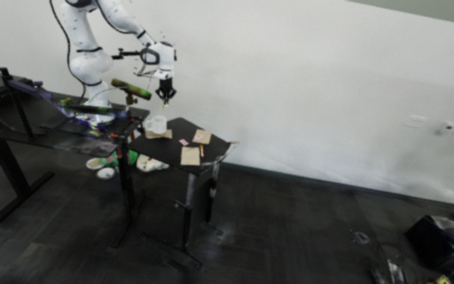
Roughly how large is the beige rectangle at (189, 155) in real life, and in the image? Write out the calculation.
True size: about 10.9 cm
Endpoints: (180, 155), (199, 155)
Size in pixels = 199 - 180 = 19 px
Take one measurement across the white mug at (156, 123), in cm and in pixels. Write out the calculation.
True size: about 12.9 cm
Endpoints: (156, 116), (156, 136)
Size in pixels = 136 - 116 = 20 px
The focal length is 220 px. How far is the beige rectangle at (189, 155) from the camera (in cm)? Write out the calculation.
Depth = focal length * true size / size in pixels = 220 * 10.9 / 19 = 126.2 cm
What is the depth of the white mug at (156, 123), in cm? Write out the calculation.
Depth = focal length * true size / size in pixels = 220 * 12.9 / 20 = 141.9 cm
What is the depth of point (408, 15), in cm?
171.5
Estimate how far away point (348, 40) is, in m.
1.845
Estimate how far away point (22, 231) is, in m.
1.748
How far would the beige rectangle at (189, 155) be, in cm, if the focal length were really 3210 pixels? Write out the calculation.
Depth = focal length * true size / size in pixels = 3210 * 10.9 / 19 = 1841.5 cm
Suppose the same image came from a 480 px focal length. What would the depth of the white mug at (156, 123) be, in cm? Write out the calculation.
Depth = focal length * true size / size in pixels = 480 * 12.9 / 20 = 309.6 cm
